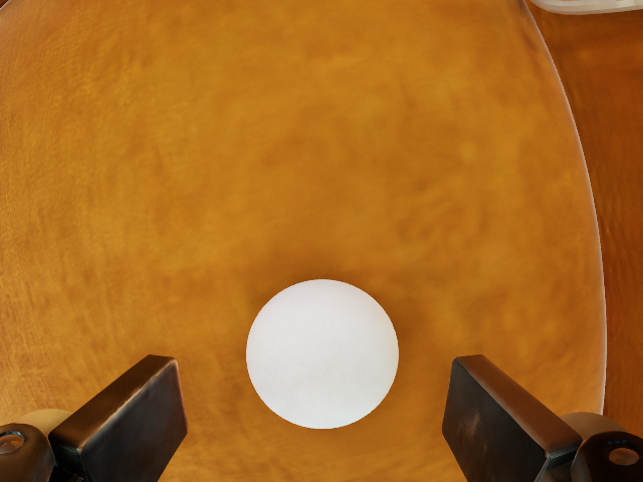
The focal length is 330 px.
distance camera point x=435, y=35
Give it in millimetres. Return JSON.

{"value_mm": 89}

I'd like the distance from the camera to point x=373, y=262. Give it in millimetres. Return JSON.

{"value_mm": 93}

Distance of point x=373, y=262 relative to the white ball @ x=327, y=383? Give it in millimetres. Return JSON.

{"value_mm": 43}

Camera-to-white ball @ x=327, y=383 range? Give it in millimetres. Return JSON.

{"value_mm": 58}

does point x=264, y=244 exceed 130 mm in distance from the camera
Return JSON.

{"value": false}

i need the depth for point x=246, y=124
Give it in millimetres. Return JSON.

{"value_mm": 90}

